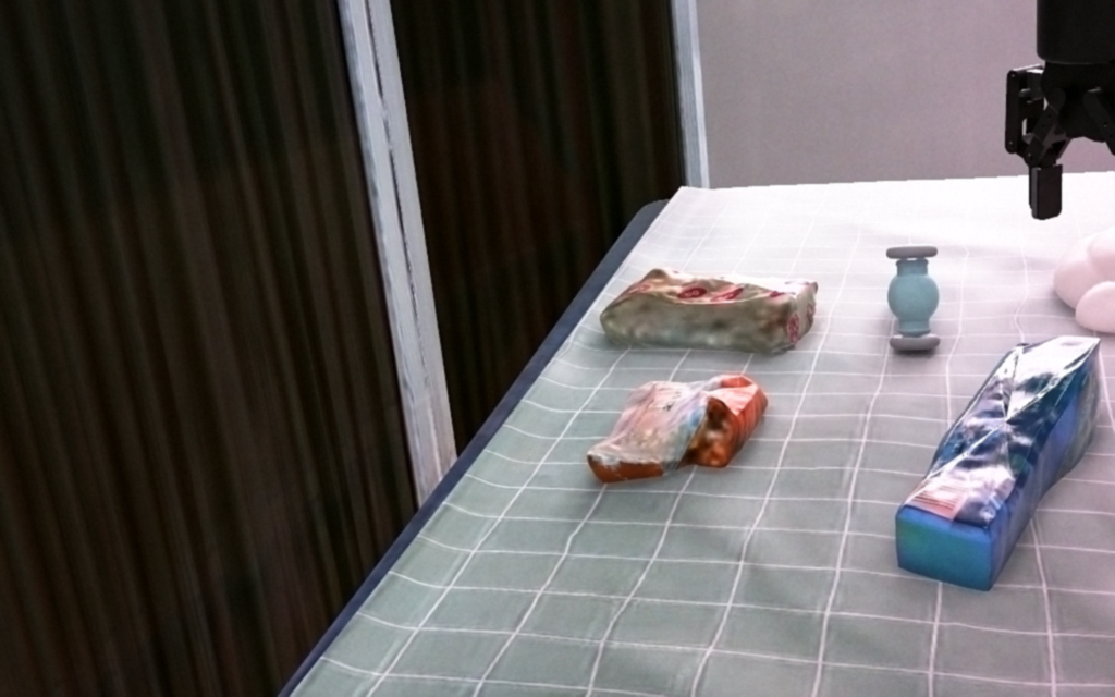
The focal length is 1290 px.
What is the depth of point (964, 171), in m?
2.743
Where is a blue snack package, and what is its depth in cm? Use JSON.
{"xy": [952, 522], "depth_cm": 60.1}
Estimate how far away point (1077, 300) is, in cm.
93.6
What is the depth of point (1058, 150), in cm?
90.4
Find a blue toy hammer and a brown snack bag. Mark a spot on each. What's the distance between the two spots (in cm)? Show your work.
Blue toy hammer: pixel (919, 295), depth ≈ 88.0 cm
Brown snack bag: pixel (702, 325), depth ≈ 94.0 cm
Gap in the image plane ≈ 14.2 cm
Depth gap = 94.0 - 88.0 = 6.0 cm
Distance = √(gap in the image plane² + depth gap²) = √(14.2² + 6.0²) = 15.4 cm
